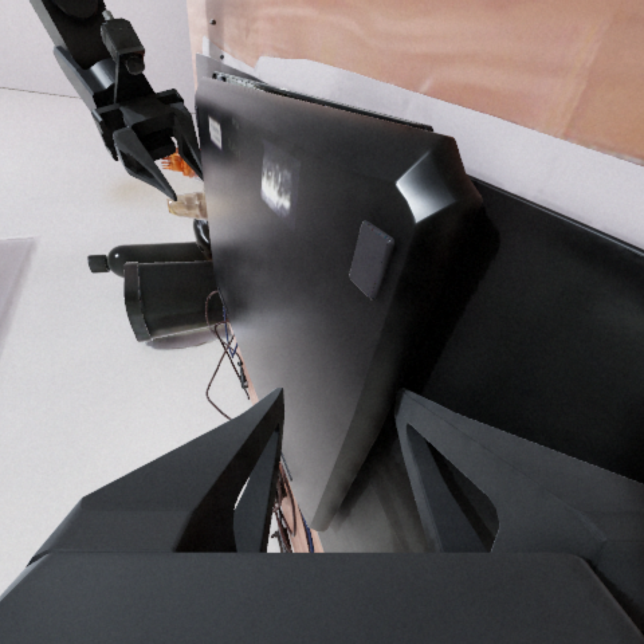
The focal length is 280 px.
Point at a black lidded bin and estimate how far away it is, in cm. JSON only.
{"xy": [168, 311], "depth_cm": 56.7}
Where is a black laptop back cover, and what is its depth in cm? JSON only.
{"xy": [389, 212], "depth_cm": 7.4}
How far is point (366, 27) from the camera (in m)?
0.106
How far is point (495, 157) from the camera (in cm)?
7.2
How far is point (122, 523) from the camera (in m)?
0.036
